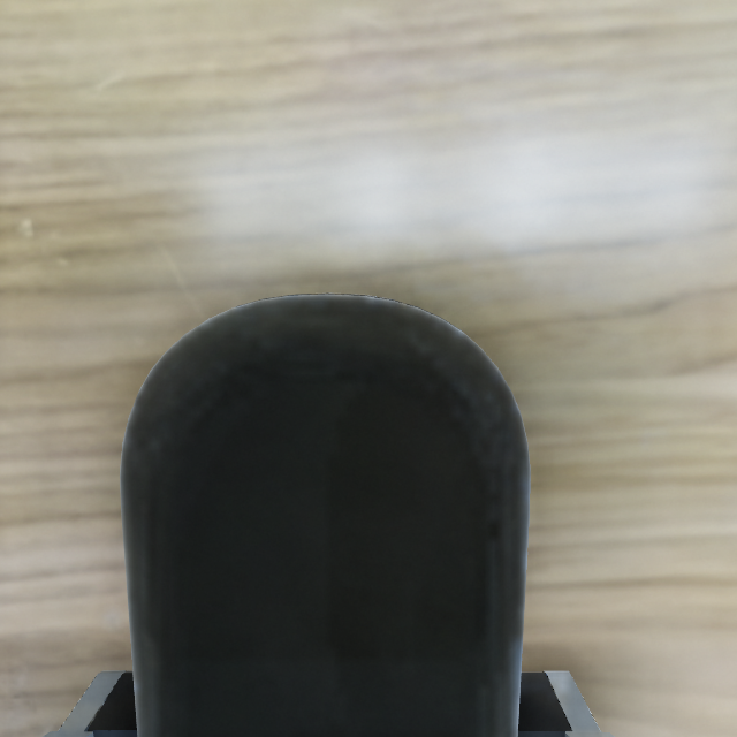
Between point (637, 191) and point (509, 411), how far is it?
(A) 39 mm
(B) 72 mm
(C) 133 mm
B
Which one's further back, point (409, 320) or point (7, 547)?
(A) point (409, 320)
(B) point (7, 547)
B
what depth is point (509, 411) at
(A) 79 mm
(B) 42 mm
A
